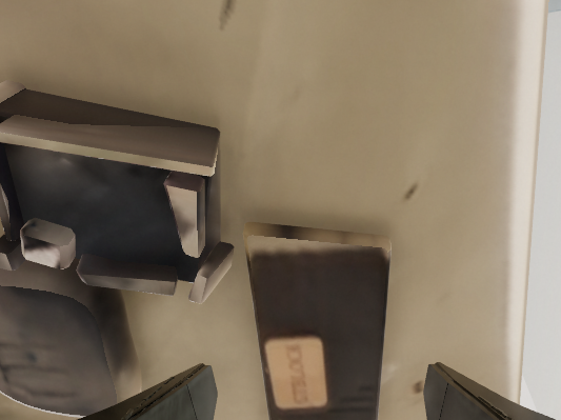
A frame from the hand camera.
How far apart sideways are the gripper tips and point (302, 233), and in what direction? Looks like 0.3 cm left.
How far apart sideways are the gripper tips and point (87, 235), and in what direction? Looks like 4.6 cm left.
How far apart sideways are the gripper tips and the black plastic clip housing seen at (112, 180), and in what direction? Looks like 3.8 cm left.
How far apart sideways are the gripper tips and point (275, 347), and in what direction? Looks like 1.2 cm left.
Distance between end-effector fingertips and the black rectangular block? That's about 1.5 cm.
What is the remaining forward travel for the fingers to reach the black plastic clip housing seen at (112, 180)? Roughly 0.5 cm ahead of the tips.
